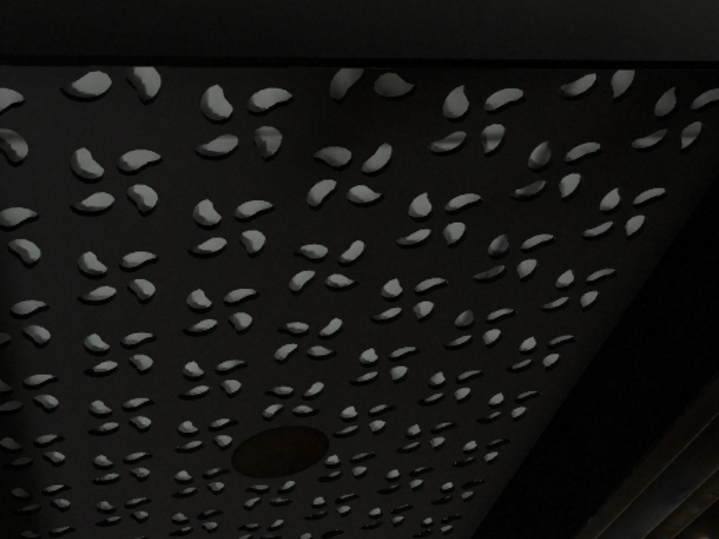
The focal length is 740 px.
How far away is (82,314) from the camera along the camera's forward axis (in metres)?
0.189

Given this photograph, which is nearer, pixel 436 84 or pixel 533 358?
pixel 436 84

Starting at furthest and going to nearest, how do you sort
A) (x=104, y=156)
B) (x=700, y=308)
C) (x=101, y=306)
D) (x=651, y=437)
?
(x=651, y=437) → (x=700, y=308) → (x=101, y=306) → (x=104, y=156)

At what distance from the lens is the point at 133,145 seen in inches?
6.09

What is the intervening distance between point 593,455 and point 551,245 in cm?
9.6

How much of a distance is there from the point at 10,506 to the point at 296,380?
0.112 meters

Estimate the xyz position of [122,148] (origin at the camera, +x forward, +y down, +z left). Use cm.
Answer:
(15.4, -2.6, 5.1)

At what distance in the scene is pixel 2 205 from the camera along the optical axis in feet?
0.513

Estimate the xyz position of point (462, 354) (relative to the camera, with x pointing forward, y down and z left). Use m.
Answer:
(0.250, 0.027, -0.032)

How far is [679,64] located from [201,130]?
92mm

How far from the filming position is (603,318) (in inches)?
10.05

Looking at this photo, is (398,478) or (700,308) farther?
(398,478)

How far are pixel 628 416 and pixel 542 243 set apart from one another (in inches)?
2.98

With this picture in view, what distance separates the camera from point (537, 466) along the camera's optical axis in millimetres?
312

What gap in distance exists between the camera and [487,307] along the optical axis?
23.4cm

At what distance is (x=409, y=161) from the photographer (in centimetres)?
18.0

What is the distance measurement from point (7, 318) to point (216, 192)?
0.066 metres

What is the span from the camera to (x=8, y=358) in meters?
0.194

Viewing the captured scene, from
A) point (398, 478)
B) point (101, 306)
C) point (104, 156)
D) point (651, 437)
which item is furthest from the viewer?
point (398, 478)

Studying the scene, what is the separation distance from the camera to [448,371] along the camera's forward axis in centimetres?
25.6

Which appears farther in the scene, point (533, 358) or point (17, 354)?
point (533, 358)

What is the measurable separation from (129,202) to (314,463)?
14.8 cm

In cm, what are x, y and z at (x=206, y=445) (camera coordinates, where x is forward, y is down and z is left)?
(25.2, 6.0, 5.2)
